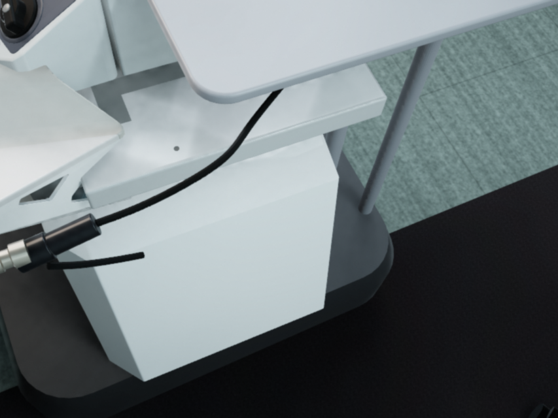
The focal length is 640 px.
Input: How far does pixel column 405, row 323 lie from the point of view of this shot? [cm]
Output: 128.1 centimeters
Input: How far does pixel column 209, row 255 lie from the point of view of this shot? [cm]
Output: 80.5 centimeters
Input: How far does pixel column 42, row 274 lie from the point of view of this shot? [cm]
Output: 106.1 centimeters
